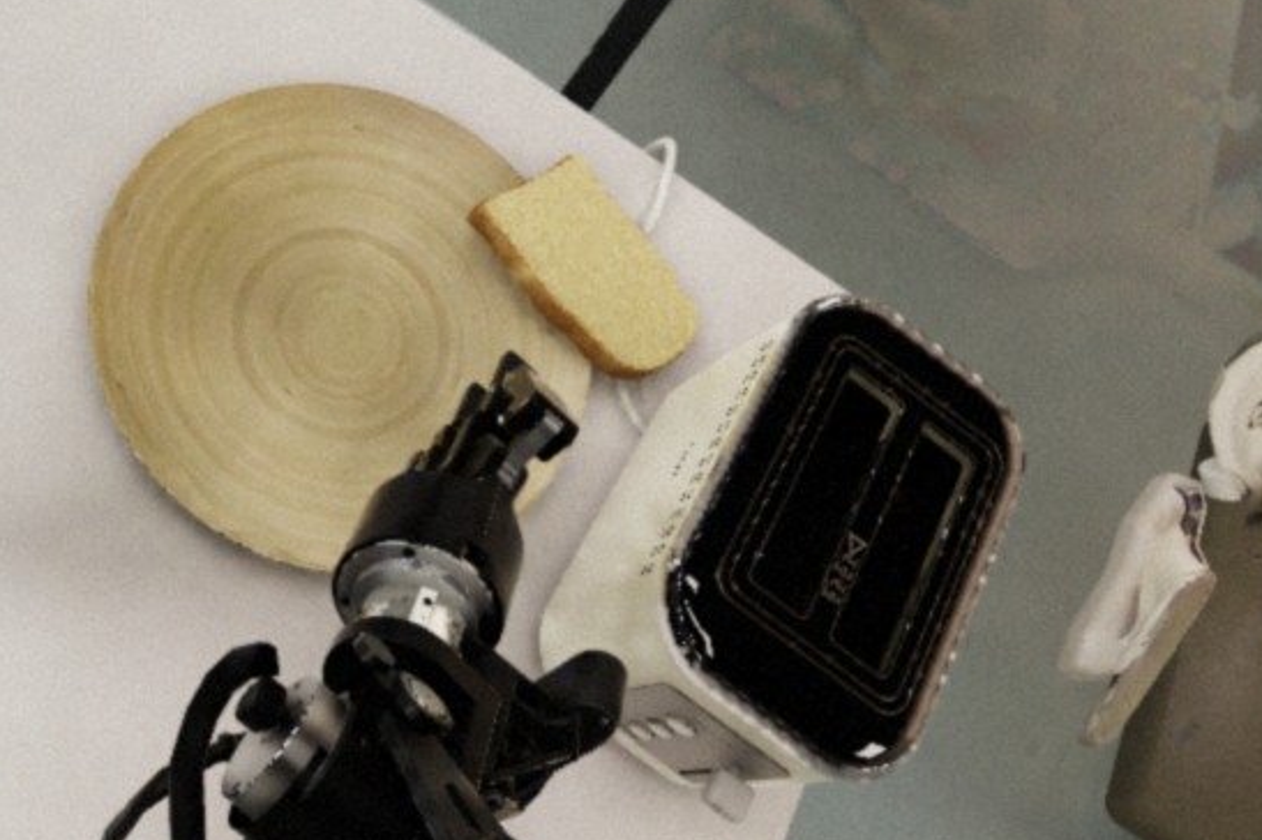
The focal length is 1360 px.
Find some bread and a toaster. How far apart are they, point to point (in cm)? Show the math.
Bread: pixel (545, 222), depth ≈ 83.0 cm
Toaster: pixel (804, 633), depth ≈ 64.8 cm
Offset across the image ≈ 23.5 cm
Depth offset = 83.0 - 64.8 = 18.2 cm
Straight-line distance = √(offset across the image² + depth offset²) = √(23.5² + 18.2²) = 29.7 cm
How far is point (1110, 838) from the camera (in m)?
1.725
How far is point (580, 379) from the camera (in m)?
0.830
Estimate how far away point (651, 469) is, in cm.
77.4
